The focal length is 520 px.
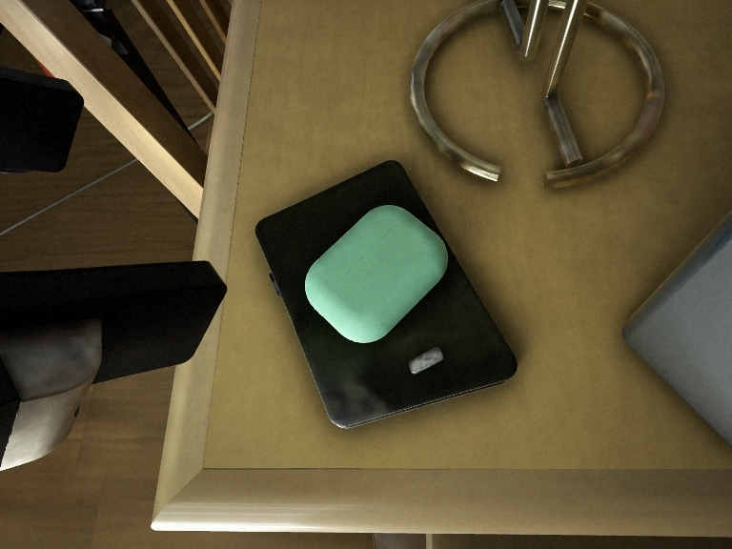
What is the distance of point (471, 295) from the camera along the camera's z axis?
22.9 centimetres

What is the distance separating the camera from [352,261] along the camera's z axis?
21.8 cm

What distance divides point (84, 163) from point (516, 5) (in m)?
1.28

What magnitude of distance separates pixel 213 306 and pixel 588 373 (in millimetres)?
185

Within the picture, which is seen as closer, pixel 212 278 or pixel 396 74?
pixel 212 278

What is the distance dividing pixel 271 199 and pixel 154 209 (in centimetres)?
105.5

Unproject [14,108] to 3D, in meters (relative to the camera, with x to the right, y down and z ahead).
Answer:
(-0.075, -0.035, 0.110)

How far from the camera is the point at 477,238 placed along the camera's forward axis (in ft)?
0.84

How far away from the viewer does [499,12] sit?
12.34 inches

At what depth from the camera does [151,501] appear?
96.8 cm

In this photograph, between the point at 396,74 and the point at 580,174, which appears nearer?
the point at 580,174

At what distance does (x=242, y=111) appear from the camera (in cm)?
30.5

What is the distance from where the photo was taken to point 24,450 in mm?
67

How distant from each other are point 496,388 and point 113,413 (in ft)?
3.33

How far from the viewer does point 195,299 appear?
90mm

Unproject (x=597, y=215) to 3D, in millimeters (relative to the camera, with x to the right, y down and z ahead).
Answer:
(113, -29, 255)

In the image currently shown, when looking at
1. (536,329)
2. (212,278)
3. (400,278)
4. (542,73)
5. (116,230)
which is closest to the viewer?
(212,278)

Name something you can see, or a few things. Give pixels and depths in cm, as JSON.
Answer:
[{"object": "metal stand", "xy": [604, 164], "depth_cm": 25.6}, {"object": "mint green earbud case", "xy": [386, 274], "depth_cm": 21.4}]
